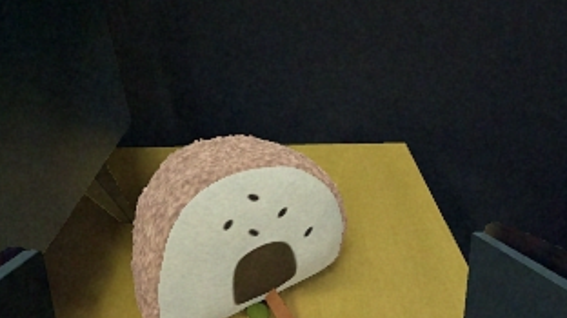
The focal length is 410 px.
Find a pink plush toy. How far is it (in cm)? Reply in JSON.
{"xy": [211, 257], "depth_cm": 34.3}
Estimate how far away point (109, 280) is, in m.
0.431
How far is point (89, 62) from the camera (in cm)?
36.6
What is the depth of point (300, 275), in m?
0.396
